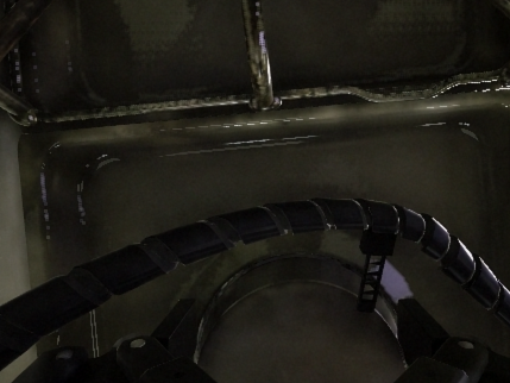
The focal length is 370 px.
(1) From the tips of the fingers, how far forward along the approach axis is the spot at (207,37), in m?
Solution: Approx. 0.008 meters.
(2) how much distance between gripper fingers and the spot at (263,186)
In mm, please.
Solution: About 59 millimeters from the spot at (263,186).
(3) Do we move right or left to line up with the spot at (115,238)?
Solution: The spot at (115,238)? left.
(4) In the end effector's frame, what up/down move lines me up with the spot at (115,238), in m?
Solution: In the end effector's frame, the vertical correction needed to align with the spot at (115,238) is 0.031 meters up.
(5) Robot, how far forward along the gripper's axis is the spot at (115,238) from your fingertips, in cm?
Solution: 0.9 centimeters in the pointing direction.
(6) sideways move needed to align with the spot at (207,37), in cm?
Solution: 4.3 centimeters to the left to line up with the spot at (207,37).
